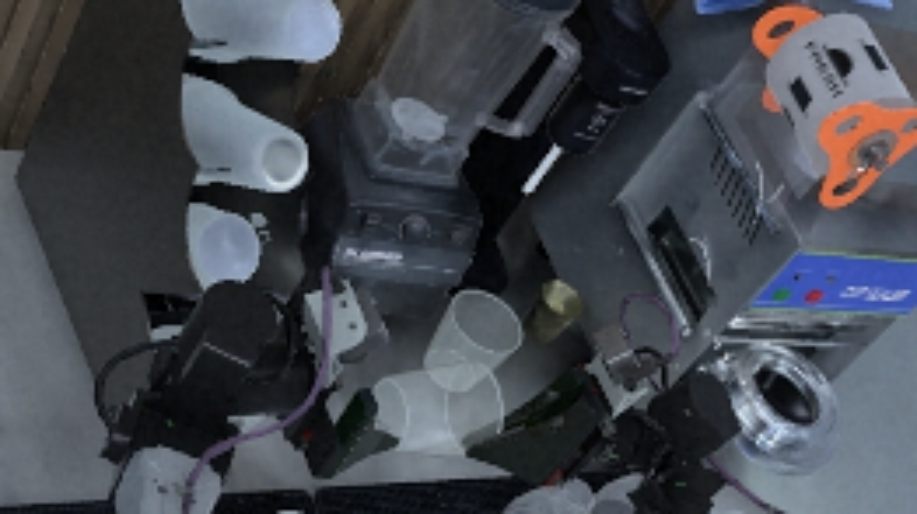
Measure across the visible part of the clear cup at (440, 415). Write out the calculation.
Physical size ~ 8.1 cm
Edges: (433, 367), (446, 457)
Size in the image = sqrt((446 - 433)**2 + (457 - 367)**2) = 91 px
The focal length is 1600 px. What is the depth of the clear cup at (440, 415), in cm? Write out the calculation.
Depth = focal length * physical size / size in the image = 1600 * 8.1 / 91 = 142.4 cm
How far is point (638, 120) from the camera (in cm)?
188.0
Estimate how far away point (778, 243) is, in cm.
171.4
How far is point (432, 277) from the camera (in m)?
1.808
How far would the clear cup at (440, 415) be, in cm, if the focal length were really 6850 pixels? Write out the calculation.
Depth = focal length * physical size / size in the image = 6850 * 8.1 / 91 = 609.7 cm
